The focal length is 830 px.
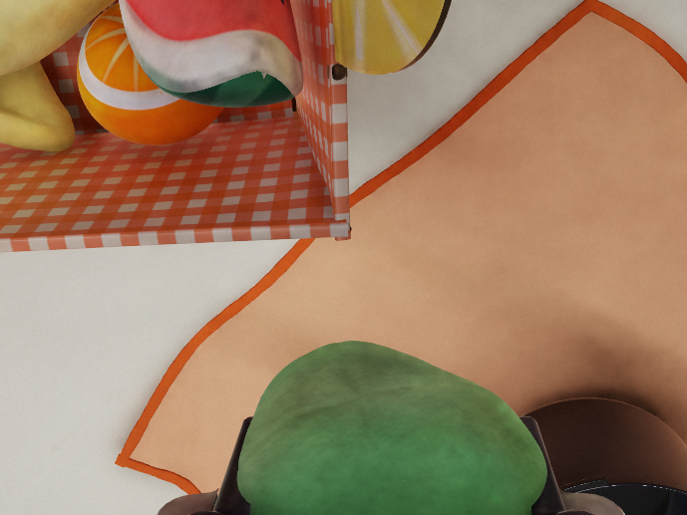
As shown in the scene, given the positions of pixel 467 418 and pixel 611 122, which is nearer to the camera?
pixel 467 418

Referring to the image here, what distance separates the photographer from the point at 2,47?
0.264 metres

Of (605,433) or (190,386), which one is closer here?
(605,433)

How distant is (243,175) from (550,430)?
0.532 ft

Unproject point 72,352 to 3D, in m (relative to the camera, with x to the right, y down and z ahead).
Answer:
(-0.117, 0.041, 0.367)

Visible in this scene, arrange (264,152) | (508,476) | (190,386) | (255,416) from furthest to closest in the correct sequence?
(190,386) > (264,152) > (255,416) > (508,476)

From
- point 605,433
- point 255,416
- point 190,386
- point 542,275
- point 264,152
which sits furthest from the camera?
point 190,386

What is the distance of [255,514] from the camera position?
160mm

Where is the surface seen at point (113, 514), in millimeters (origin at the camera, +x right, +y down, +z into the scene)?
(-106, 118, 393)

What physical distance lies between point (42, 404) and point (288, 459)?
24.8 cm

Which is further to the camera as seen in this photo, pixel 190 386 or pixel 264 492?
pixel 190 386

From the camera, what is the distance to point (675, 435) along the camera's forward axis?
34.2 cm

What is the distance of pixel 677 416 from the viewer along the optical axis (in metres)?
0.363

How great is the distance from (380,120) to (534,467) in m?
0.194

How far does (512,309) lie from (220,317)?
4.86 inches

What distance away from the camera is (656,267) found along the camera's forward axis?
34.1 centimetres

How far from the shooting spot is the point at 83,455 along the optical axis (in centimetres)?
38.4

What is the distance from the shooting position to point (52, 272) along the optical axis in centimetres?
35.6

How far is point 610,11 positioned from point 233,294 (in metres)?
0.189

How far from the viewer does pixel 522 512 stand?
0.512ft

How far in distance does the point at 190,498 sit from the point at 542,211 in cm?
21.1

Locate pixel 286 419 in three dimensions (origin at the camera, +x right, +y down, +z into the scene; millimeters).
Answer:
(-11, 33, 171)

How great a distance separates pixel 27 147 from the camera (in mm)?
300
